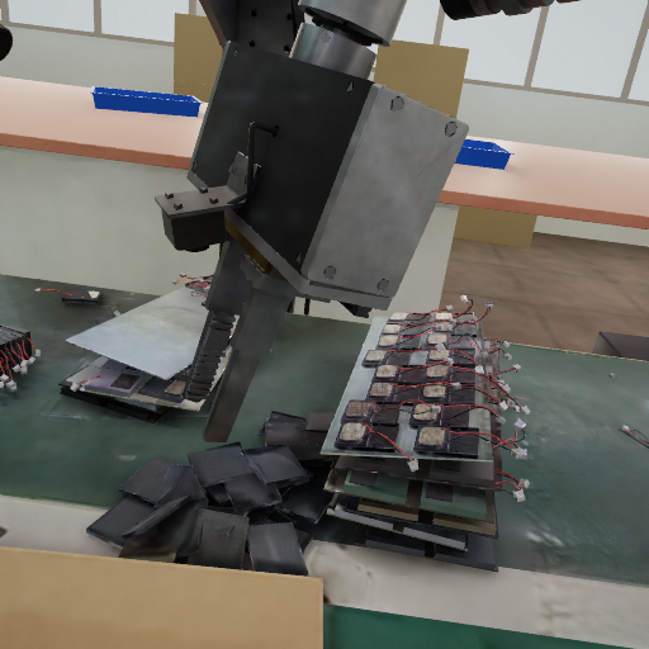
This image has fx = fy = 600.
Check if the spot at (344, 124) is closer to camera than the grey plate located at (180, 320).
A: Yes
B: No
A
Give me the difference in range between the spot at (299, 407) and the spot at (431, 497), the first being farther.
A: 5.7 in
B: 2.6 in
A
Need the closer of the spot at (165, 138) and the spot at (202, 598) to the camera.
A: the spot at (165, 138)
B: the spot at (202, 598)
B
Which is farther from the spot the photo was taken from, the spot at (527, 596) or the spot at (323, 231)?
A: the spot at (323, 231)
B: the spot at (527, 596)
B
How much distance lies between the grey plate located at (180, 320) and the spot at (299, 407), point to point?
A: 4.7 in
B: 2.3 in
A
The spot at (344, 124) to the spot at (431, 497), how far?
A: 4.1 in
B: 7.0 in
B
